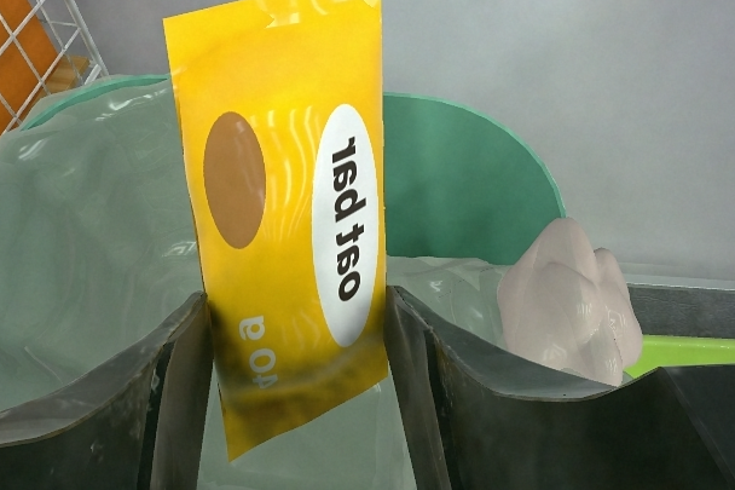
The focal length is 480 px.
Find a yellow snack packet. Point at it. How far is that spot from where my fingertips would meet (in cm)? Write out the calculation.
Where the fingertips would meet: pixel (293, 279), depth ≈ 14.4 cm
Yellow snack packet: pixel (283, 328), depth ≈ 12.6 cm
Ahead = object depth - fingertip depth = 12.6 - 14.4 = -1.8 cm
Right of the fingertips ≈ -0.2 cm
Down from the fingertips ≈ 1.1 cm
Total distance = sqrt(ahead^2 + right^2 + down^2) = sqrt((-1.8)^2 + (-0.2)^2 + 1.1^2) = 2.1 cm
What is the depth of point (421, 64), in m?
0.298
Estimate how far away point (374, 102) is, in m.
0.128
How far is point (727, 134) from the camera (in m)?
0.328
